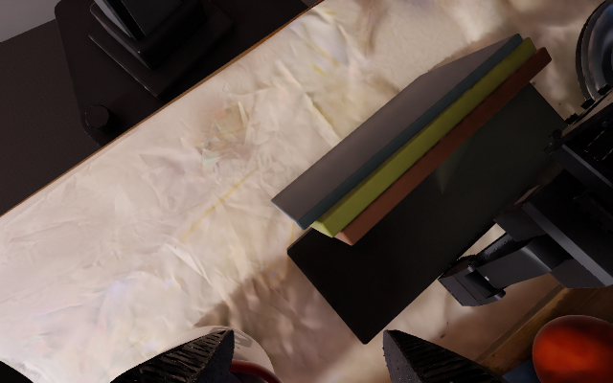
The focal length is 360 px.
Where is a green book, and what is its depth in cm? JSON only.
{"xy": [333, 220], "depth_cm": 22.0}
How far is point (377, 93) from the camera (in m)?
0.38
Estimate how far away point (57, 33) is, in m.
1.12
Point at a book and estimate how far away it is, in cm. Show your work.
Location: (393, 119)
Edges: (286, 215), (492, 44)
Span in pixels = √((492 − 286)² + (215 − 44)²) = 268 px
True span ≈ 20.5 cm
Depth = focal length × true span / span in pixels = 360 × 20.5 / 268 = 27.5 cm
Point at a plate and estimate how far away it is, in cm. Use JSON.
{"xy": [586, 98], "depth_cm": 35.3}
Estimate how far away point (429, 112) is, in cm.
24.0
